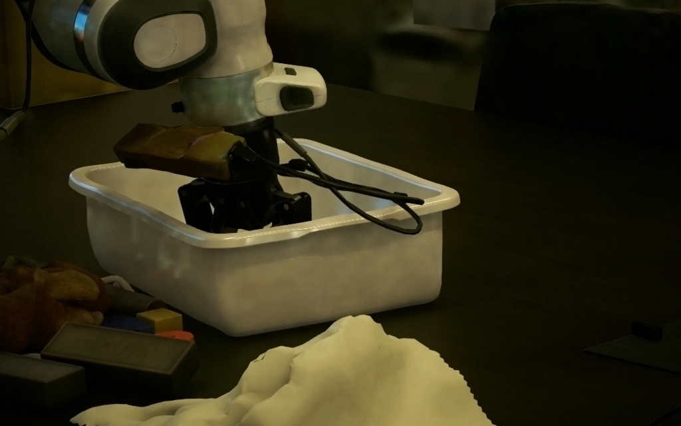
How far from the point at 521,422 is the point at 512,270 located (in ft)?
1.573

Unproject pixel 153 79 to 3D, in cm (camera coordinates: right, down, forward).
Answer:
(-16.3, -11.6, 217.1)

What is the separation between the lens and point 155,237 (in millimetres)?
2328

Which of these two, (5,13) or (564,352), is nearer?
(564,352)

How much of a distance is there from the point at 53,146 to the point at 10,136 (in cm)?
9.9

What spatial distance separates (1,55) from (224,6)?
1.241 metres

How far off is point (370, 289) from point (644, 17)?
2.847ft

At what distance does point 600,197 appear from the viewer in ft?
9.018

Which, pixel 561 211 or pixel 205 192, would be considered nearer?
pixel 205 192

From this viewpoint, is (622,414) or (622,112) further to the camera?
(622,112)

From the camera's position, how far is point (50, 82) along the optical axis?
11.231 ft

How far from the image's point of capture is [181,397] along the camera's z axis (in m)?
2.084

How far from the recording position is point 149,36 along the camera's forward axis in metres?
2.154

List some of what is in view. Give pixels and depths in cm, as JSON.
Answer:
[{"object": "dark grey block", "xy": [108, 361], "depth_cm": 208.8}]

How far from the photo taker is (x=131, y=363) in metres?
2.082

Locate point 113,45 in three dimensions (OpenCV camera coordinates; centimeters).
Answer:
(-19.5, -14.4, 214.9)

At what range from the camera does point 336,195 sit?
222.1cm

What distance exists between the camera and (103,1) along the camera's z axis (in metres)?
2.164
